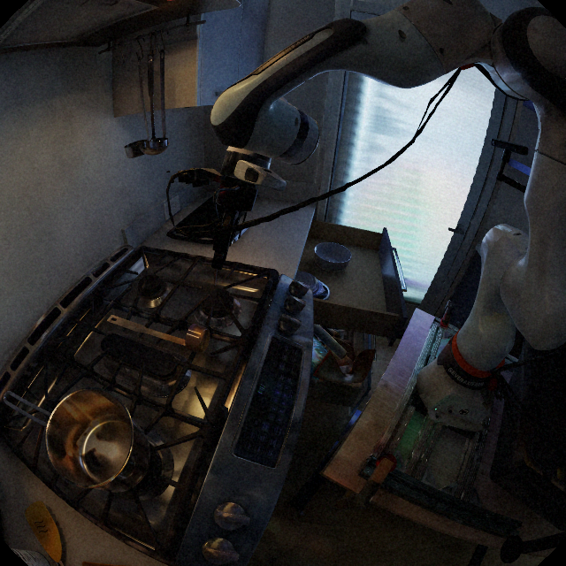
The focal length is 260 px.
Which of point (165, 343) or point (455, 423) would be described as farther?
point (165, 343)

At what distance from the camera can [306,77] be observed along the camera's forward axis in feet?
0.795

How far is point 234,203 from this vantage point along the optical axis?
1.495 feet

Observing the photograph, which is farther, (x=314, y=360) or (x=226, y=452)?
(x=314, y=360)

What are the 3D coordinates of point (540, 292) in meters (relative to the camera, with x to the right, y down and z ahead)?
(0.329, 0.012, 0.219)

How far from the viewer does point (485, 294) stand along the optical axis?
0.354 m

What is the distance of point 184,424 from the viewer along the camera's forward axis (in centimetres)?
47.3

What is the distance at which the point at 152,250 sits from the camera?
0.845 m

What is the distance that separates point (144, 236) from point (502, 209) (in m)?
1.795

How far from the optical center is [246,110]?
0.913 ft

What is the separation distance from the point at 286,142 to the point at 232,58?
0.673 metres

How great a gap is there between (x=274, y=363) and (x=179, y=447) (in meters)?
0.278

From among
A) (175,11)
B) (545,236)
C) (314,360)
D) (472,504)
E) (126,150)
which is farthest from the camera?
(314,360)

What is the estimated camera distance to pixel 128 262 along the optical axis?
30.89 inches

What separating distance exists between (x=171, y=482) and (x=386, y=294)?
3.330 ft

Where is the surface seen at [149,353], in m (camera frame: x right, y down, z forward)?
(-0.323, 0.169, 0.560)

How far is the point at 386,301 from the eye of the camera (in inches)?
41.24
